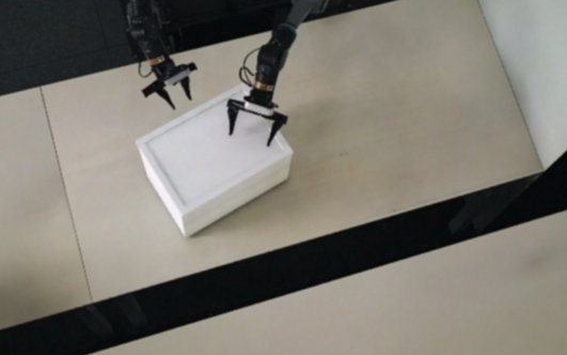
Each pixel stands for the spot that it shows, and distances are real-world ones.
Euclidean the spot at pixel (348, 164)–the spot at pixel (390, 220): 0.80 metres
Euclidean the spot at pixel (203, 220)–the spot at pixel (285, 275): 0.87 metres
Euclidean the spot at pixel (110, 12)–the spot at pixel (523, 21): 1.80 metres
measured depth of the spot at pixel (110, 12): 3.36 metres
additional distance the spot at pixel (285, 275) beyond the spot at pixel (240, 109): 0.92 metres
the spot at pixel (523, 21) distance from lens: 2.33 metres
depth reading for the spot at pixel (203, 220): 2.23 metres
